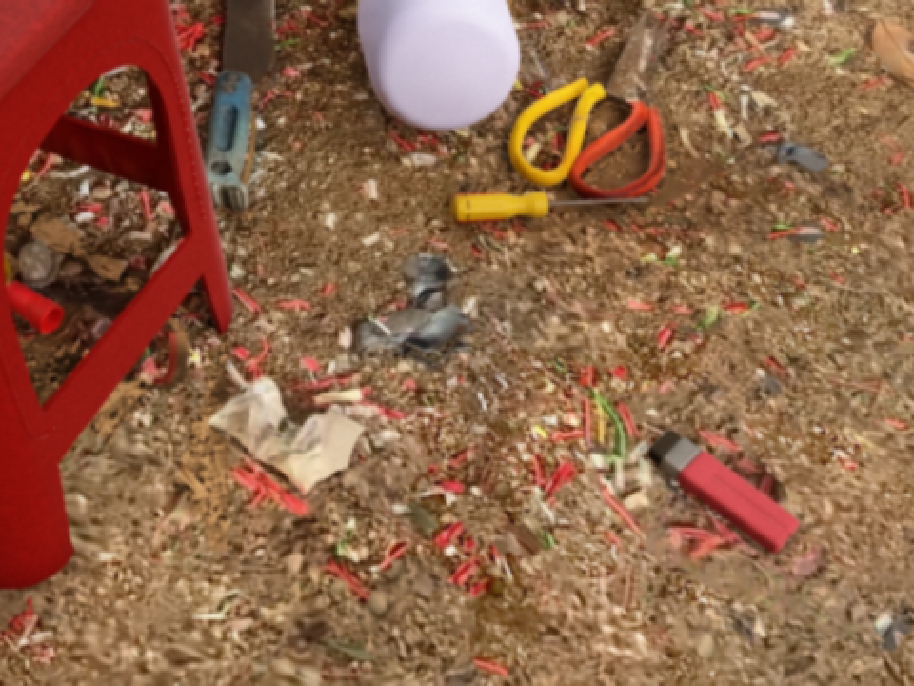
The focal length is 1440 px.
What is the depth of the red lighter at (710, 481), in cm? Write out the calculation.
True size ≈ 8.4 cm
Endpoints: (657, 441), (788, 539)
Size in the image = √((788 - 657)² + (539 - 441)²) = 164 px
Depth = focal length × true size / size in the image = 1440 × 8.4 / 164 = 73.8 cm
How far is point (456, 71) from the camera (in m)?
0.858
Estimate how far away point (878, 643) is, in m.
0.711
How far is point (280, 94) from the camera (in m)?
0.923
